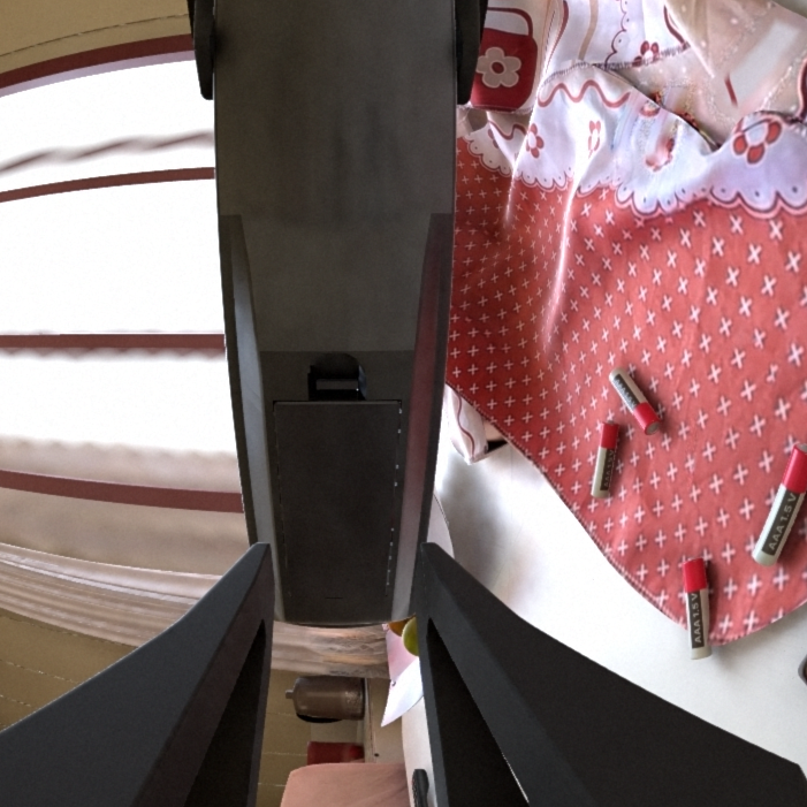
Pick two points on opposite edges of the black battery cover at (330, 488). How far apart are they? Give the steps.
Actual size ≈ 2.4 cm
Endpoints: (280, 488), (394, 488)
Apparent size = 394 - 280 = 114 px
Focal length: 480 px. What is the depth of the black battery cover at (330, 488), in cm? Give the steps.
Depth = focal length · actual size / apparent size = 480 · 2.4 / 114 = 10.1 cm
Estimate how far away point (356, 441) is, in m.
0.094
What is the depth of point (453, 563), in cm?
7.5
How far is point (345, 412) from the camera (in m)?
0.092
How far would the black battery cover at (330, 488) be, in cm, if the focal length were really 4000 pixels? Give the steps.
Depth = focal length · actual size / apparent size = 4000 · 2.4 / 114 = 84.2 cm
